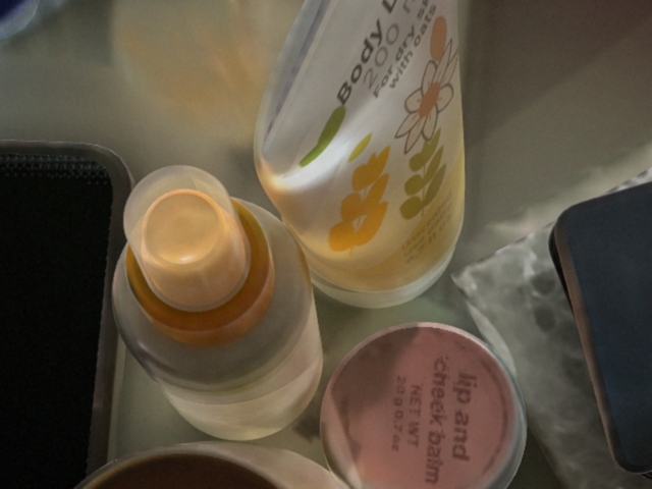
### How far is the brown round container at pixel <299, 473> located from the orange collared bottle at pixel <261, 387>?
1.0 inches

### Camera-to-brown round container at pixel <299, 473> range?
Depth: 14.0 inches.

### Could you estimate how far the orange collared bottle at pixel <261, 387> is from the camera?
Close to 13.5 inches.

### Does the surface at <236, 356> or the surface at <408, 388> sit farther from the camera?
The surface at <408, 388>, by depth.

### By what amount is the surface at <60, 337> deeper than the surface at <441, 14>?
It's 3.9 inches deeper.

### Give me the depth of the surface at <88, 367>.
Close to 15.9 inches.

